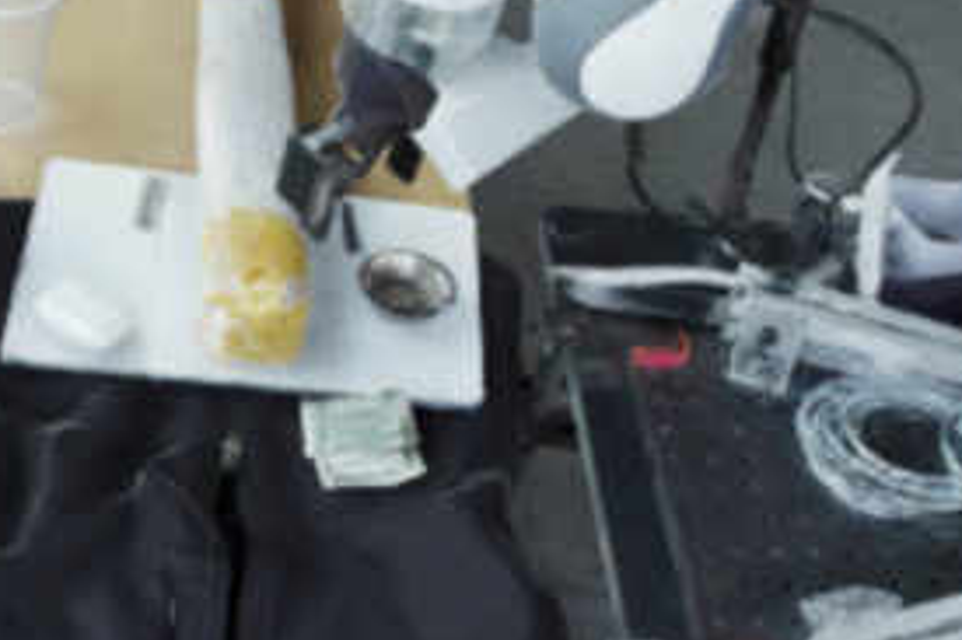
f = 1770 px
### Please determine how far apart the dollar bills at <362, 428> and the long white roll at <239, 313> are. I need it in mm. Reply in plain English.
Around 104 mm.

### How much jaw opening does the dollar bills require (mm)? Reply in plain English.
Close to 70 mm.

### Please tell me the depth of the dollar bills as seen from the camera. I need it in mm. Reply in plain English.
Roughly 1111 mm.

